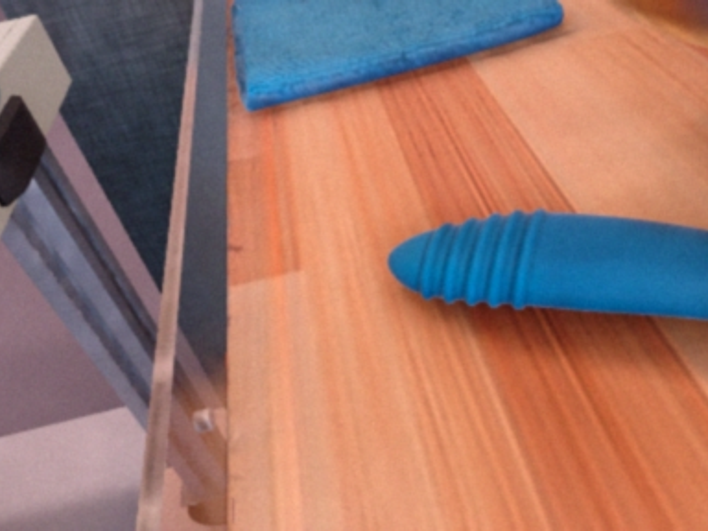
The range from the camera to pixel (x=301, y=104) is 0.19m.
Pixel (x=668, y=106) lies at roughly 0.16m from the camera.
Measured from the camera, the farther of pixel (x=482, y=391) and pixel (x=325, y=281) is pixel (x=325, y=281).
